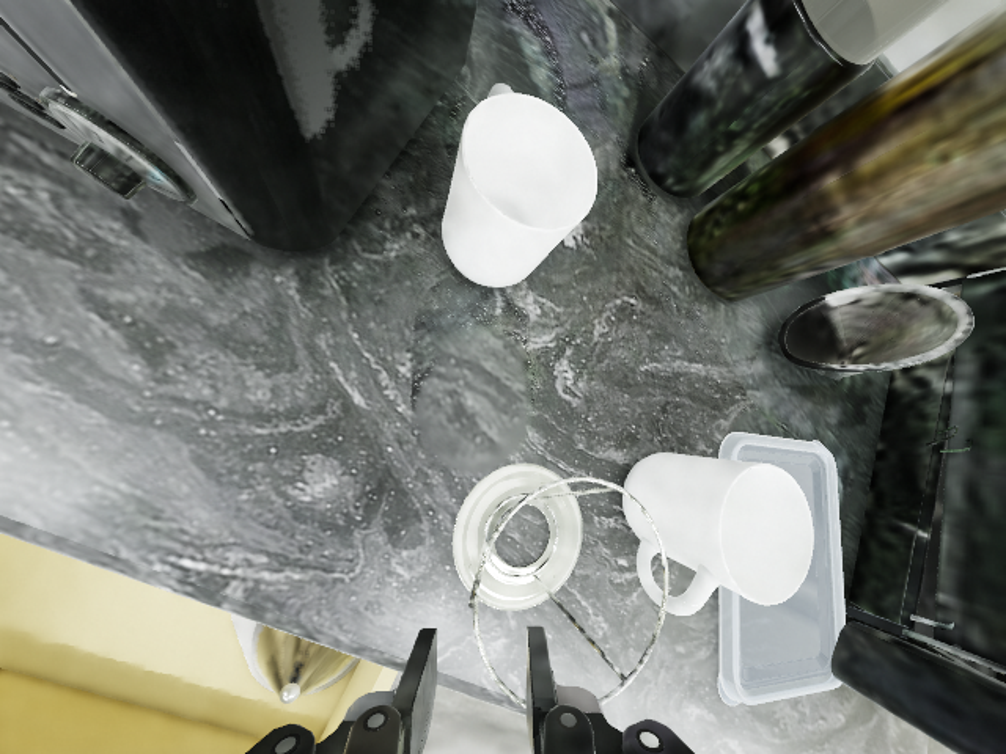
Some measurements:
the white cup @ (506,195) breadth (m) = 0.070
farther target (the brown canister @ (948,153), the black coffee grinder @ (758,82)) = black coffee grinder
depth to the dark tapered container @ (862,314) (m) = 0.349
